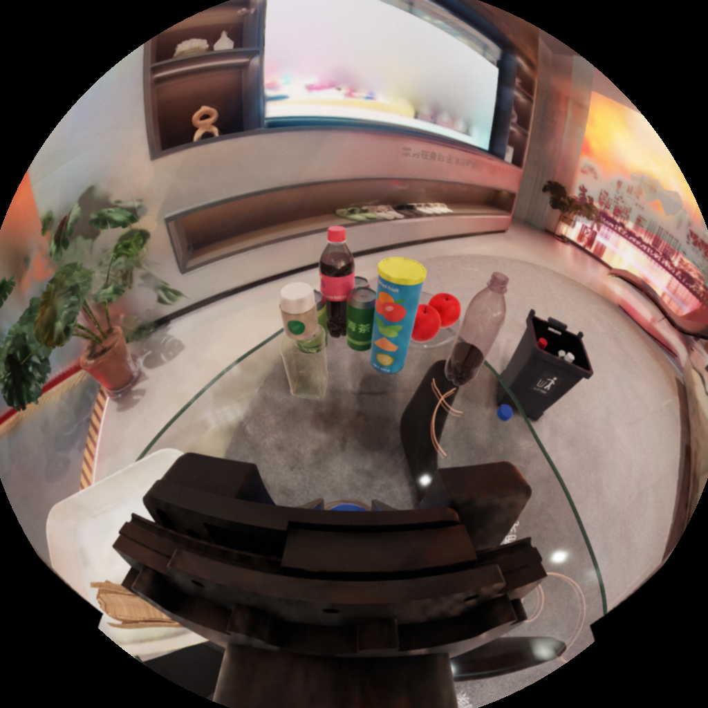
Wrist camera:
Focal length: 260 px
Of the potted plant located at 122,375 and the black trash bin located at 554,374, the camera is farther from the potted plant.
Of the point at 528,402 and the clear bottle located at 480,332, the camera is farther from the point at 528,402.
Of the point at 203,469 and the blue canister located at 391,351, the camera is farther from the blue canister located at 391,351.
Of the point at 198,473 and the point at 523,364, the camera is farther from the point at 523,364.
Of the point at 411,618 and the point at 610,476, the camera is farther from the point at 610,476.
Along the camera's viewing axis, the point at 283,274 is 145 centimetres out.
